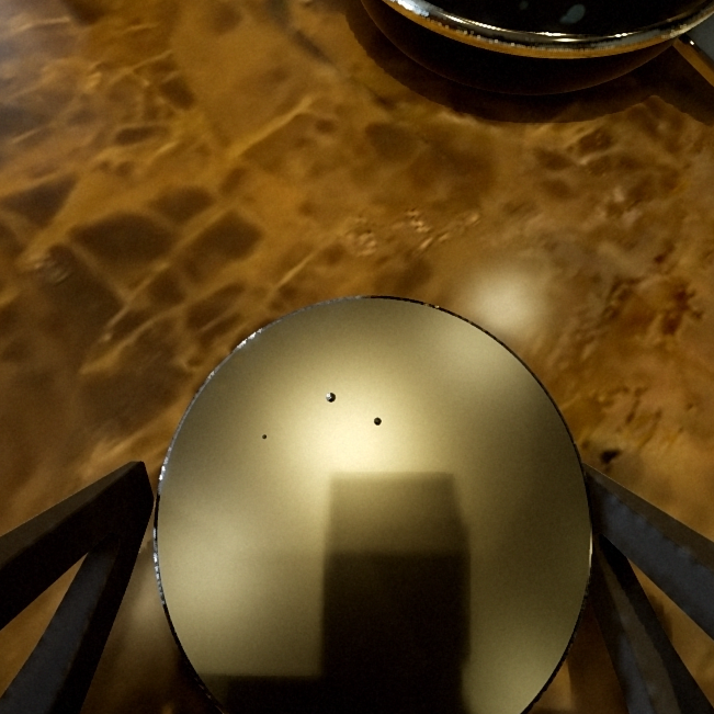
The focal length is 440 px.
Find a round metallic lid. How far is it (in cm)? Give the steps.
Pixel: (348, 543)
Edge pixels: (154, 512), (592, 512)
Size in pixels = 592 - 154 = 438 px
True size ≈ 8.9 cm
Distance = focal length * true size / size in pixels = 440 * 8.9 / 438 = 8.9 cm
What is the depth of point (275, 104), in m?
0.175
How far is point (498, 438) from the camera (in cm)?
9.3
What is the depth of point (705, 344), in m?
0.141
